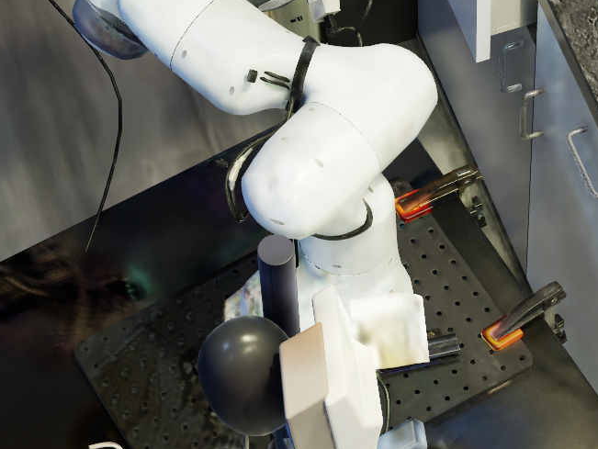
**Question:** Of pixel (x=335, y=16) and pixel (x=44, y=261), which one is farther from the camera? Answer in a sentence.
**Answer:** Pixel (x=335, y=16) is further away.

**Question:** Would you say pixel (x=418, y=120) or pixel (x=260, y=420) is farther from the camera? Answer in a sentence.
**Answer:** It would be pixel (x=418, y=120).

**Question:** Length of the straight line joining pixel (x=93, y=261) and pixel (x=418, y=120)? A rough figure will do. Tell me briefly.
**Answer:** Around 2 ft.

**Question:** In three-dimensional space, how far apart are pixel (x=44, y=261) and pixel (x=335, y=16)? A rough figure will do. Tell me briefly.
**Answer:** Somewhere around 4 ft.

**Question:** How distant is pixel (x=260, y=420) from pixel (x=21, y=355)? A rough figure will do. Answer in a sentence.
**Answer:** My estimate is 3 ft.

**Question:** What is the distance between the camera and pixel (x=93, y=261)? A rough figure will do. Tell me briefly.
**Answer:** Maybe 12 ft.

